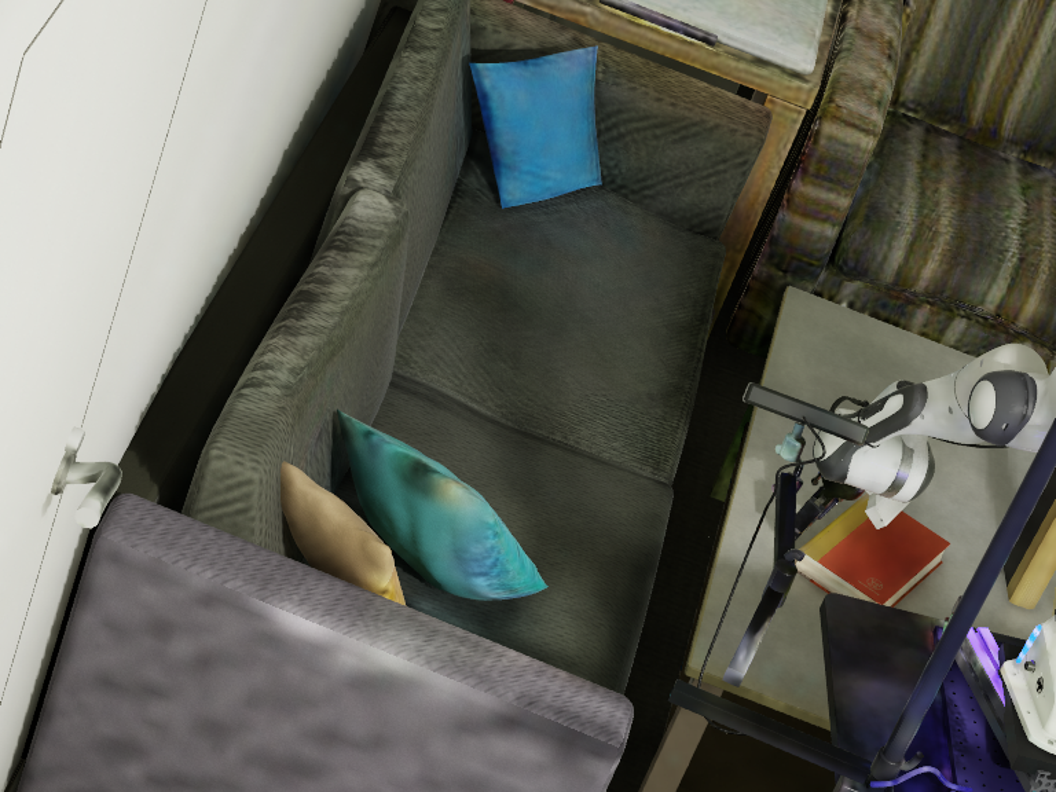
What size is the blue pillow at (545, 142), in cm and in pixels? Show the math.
True size ≈ 25.1 cm
Edge pixels: (534, 59), (553, 197)
Size in the image = √((553 − 534)² + (197 − 59)²) = 139 px
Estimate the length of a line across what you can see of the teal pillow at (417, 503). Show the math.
True size ≈ 35.1 cm
Edge pixels: (341, 433), (518, 597)
Size in the image = √((518 − 341)² + (597 − 433)²) = 241 px
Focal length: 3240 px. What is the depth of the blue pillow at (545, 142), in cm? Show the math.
Depth = focal length × true size ÷ size in the image = 3240 × 25.1 ÷ 139 = 585.1 cm
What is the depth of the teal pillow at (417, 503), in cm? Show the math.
Depth = focal length × true size ÷ size in the image = 3240 × 35.1 ÷ 241 = 471.9 cm
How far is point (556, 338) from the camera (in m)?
5.499
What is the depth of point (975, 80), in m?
6.343
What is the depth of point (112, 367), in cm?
403.5
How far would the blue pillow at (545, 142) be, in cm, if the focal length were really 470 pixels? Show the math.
Depth = focal length × true size ÷ size in the image = 470 × 25.1 ÷ 139 = 84.9 cm
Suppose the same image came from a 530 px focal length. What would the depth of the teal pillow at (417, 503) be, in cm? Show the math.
Depth = focal length × true size ÷ size in the image = 530 × 35.1 ÷ 241 = 77.2 cm
